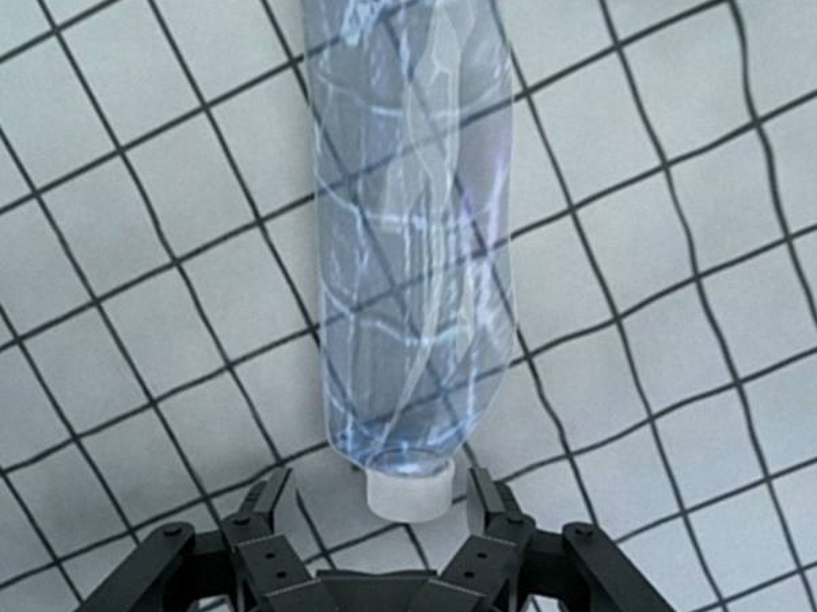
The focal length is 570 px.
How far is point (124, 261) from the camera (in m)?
0.23
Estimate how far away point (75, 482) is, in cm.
25.0
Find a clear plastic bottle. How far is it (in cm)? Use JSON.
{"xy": [441, 76], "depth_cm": 17.7}
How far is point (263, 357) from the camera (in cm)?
23.8
